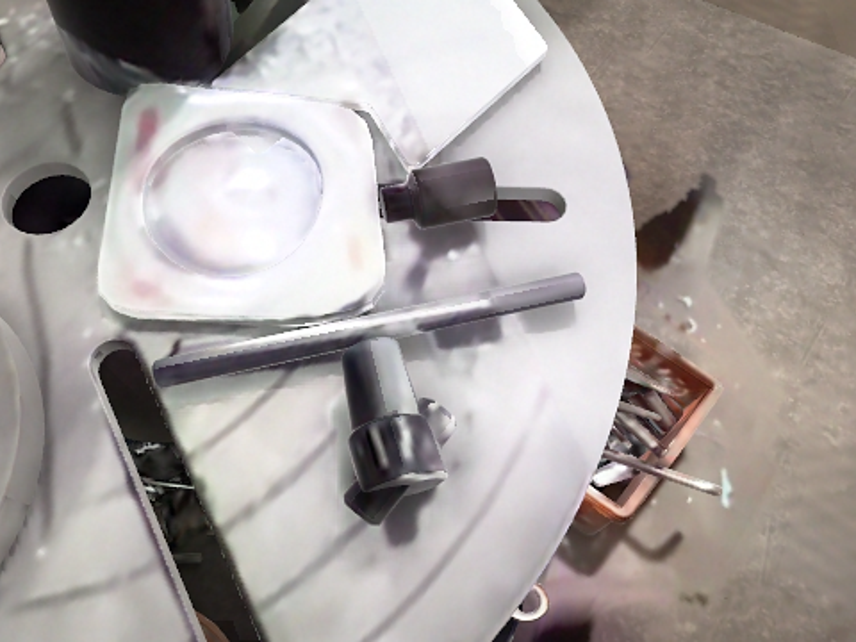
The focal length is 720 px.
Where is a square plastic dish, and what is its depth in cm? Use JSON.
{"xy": [284, 220], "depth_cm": 19.7}
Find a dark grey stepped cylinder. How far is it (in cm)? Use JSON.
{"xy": [403, 455], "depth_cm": 15.0}
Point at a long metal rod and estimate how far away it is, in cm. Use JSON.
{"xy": [213, 368], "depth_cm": 17.1}
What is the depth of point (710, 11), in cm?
86.4
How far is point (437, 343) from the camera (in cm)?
18.4
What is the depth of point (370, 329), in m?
0.175
